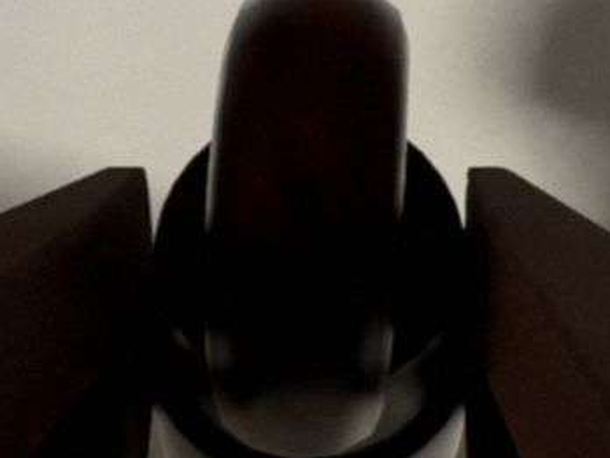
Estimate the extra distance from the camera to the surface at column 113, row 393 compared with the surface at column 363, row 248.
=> 2.2 centimeters
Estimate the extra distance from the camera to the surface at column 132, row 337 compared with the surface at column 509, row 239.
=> 2.3 centimeters
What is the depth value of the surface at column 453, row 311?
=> 10.1 centimeters
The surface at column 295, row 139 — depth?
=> 8.4 centimeters
